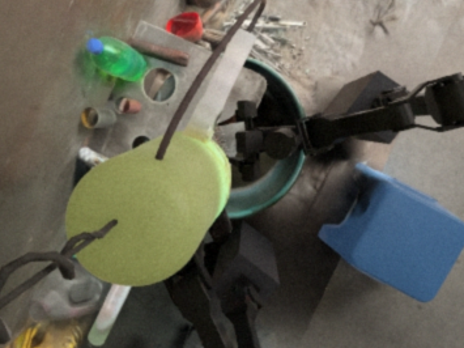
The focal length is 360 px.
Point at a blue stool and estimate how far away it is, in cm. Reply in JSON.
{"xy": [424, 249], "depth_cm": 101.2}
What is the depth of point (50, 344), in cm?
112.8
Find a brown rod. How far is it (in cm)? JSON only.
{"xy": [170, 54], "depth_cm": 98.3}
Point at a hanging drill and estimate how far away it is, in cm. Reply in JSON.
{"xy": [124, 237], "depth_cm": 26.5}
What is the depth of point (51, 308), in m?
1.090
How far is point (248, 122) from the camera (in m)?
0.842
